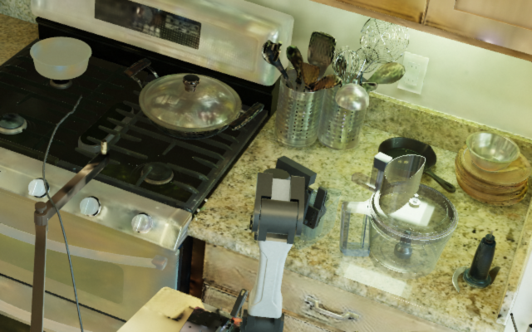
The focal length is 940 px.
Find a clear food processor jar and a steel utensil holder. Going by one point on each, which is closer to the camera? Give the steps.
Clear food processor jar: pixel (381, 250), depth ≈ 216.1 cm
Steel utensil holder: pixel (284, 101), depth ≈ 249.0 cm
Comparison: 216.1 < 249.0
Answer: clear food processor jar
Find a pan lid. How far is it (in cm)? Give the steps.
Position in the image: (164, 104)
Edge pixels: (139, 102), (240, 102)
Apparent size = 240 - 139 = 101 px
True size ≈ 27.1 cm
Distance from the camera = focal length × true size / apparent size = 940 × 27.1 / 101 = 252.2 cm
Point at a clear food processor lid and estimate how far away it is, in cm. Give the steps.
Position in the image: (396, 178)
Edge pixels: (378, 152), (431, 238)
Apparent size = √((431 - 378)² + (238 - 152)²) = 101 px
True size ≈ 22.9 cm
Distance from the camera = focal length × true size / apparent size = 940 × 22.9 / 101 = 213.1 cm
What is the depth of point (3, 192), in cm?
236.5
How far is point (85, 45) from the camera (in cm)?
270.8
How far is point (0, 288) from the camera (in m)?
2.577
